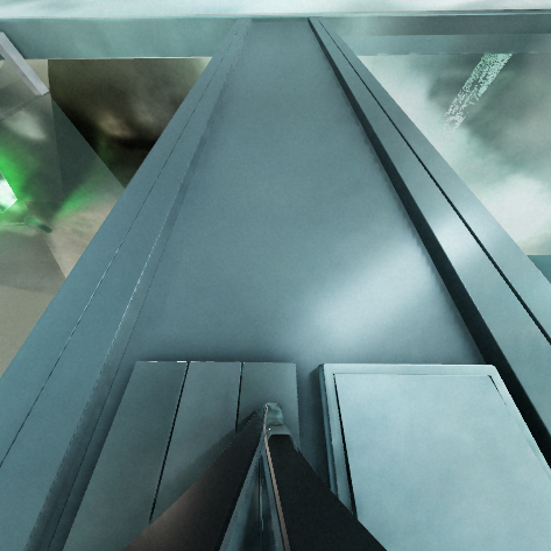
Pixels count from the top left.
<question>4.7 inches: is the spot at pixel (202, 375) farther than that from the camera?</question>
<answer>No.</answer>
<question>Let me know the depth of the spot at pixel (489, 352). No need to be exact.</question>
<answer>~10 centimetres.</answer>
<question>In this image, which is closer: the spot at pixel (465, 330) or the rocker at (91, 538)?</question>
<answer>The rocker at (91, 538).</answer>
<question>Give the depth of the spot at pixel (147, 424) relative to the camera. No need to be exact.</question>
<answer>~8 centimetres.</answer>
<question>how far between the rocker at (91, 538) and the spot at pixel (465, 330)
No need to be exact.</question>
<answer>~20 centimetres.</answer>
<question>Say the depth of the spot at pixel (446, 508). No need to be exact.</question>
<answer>~7 centimetres.</answer>
